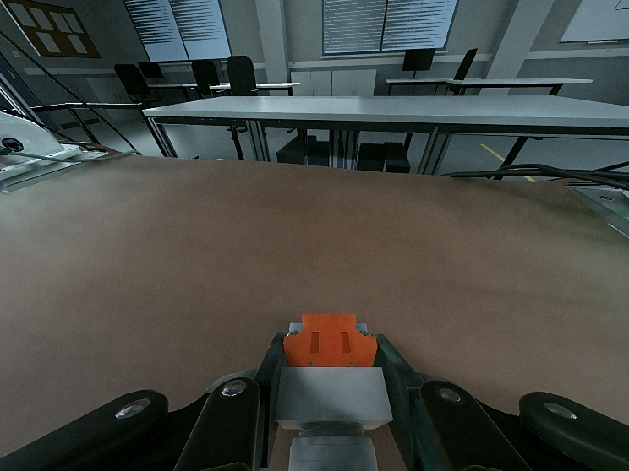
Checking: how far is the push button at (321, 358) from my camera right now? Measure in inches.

Around 2.8 inches.

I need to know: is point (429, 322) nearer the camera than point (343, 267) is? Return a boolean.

true

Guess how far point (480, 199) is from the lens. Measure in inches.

Around 10.2 inches.

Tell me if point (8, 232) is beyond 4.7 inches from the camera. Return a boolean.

true

